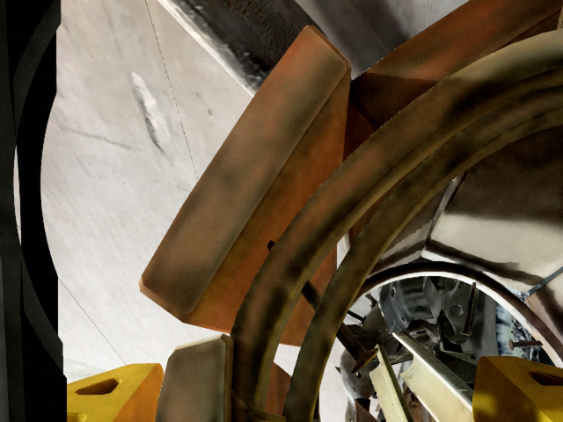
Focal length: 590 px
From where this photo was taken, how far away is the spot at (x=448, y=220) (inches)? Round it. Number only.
9

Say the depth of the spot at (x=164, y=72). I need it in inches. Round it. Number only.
25

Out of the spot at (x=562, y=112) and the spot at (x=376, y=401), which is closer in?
spot at (x=562, y=112)

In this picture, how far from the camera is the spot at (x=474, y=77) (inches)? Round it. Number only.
3

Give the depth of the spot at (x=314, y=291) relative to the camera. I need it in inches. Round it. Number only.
3

